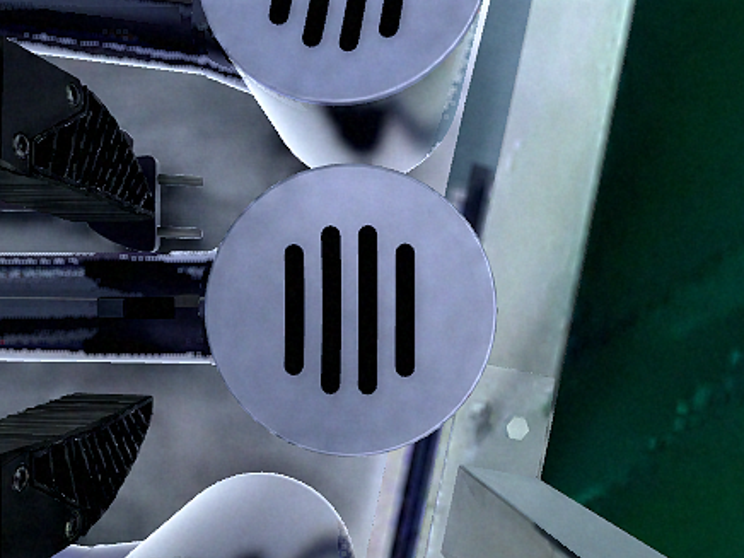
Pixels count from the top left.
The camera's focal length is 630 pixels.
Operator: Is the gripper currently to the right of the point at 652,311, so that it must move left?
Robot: No.
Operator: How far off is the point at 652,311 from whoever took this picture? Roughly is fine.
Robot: 28 centimeters.
